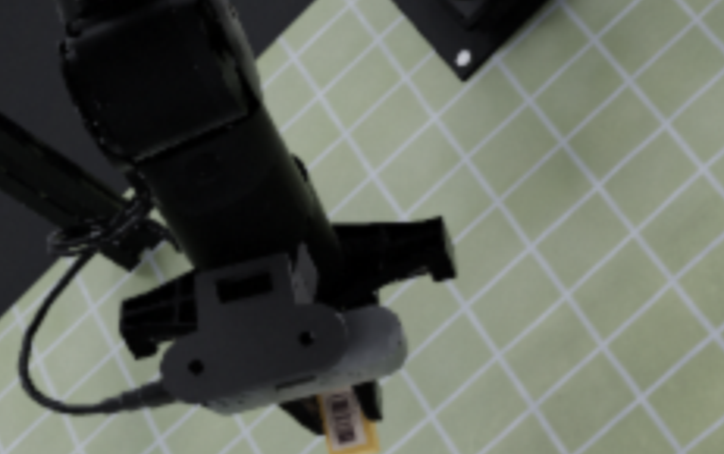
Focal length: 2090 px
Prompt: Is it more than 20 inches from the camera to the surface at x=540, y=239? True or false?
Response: True

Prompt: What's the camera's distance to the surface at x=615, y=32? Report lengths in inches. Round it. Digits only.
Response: 45

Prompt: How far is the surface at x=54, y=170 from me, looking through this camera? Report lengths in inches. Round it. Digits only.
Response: 47

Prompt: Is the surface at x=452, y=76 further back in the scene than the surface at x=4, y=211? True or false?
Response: False

